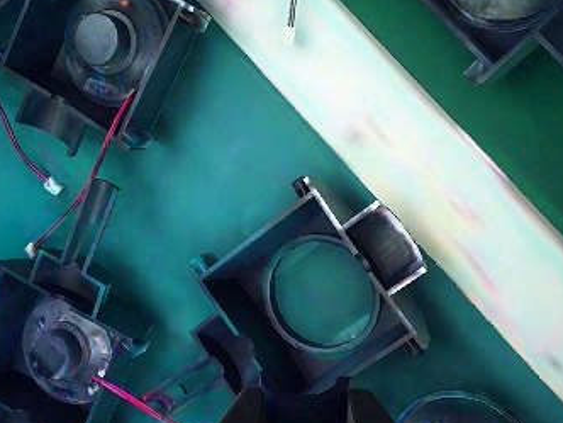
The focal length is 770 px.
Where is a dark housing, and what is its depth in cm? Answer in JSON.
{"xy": [89, 70], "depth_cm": 30.3}
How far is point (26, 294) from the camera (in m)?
0.326
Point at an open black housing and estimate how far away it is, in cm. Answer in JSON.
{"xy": [34, 335], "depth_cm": 32.7}
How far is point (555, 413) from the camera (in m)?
0.272
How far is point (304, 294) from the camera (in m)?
0.298
